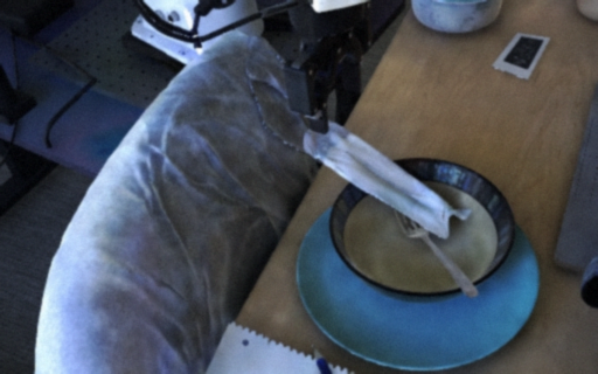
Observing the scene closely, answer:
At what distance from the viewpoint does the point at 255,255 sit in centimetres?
83.6

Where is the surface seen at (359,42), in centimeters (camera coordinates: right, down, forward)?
(6.3, -15.2, 74.0)

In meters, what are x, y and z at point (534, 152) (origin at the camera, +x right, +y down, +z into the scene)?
(0.307, -0.045, 0.917)

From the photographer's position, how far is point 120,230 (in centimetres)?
68.0

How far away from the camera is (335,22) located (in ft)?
2.166

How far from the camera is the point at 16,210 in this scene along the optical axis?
2.018m

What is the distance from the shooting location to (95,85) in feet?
3.756

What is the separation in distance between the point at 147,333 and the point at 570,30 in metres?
0.807

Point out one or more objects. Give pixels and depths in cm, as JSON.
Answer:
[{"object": "pen", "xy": [324, 365], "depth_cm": 70.5}, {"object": "utensil", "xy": [454, 270], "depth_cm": 71.9}, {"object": "round container", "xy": [445, 19], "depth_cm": 109.2}, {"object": "long whitish strip", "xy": [417, 202], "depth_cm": 81.8}, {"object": "white-bordered rectangle", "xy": [514, 63], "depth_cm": 104.4}]

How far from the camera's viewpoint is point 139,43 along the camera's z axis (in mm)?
1144

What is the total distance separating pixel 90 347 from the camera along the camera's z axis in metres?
0.598

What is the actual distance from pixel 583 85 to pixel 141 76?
67.8 centimetres

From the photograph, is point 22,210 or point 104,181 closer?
point 104,181

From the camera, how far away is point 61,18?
4.341ft

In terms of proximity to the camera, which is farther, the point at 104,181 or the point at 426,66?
the point at 426,66

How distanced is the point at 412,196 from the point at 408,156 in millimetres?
125

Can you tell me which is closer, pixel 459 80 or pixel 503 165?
pixel 503 165

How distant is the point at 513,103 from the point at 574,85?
0.095m
